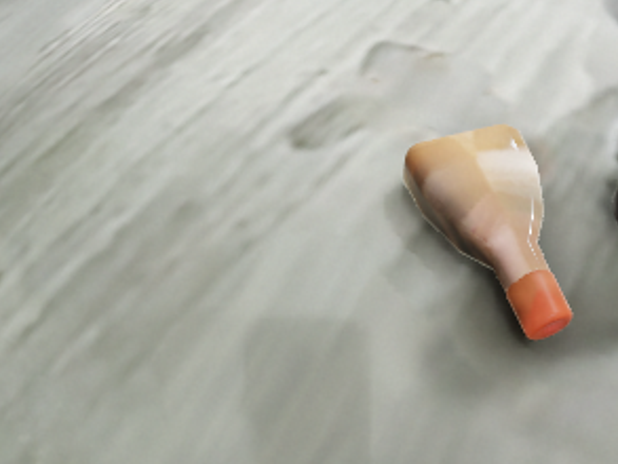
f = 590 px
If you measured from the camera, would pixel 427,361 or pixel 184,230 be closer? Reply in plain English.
Checking pixel 427,361 against pixel 184,230, the one with less depth is pixel 427,361.
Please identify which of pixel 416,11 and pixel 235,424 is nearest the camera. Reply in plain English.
Depth-wise, of pixel 416,11 and pixel 235,424, the nearer is pixel 235,424.
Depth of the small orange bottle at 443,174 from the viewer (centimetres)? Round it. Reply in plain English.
Seen from the camera, the small orange bottle at 443,174 lies at a depth of 14cm.
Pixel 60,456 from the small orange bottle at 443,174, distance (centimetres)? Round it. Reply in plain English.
The small orange bottle at 443,174 lies at a distance from pixel 60,456 of about 12cm.
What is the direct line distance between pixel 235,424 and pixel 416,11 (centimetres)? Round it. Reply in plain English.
As the crow flies, pixel 235,424 to pixel 416,11 is 16cm.
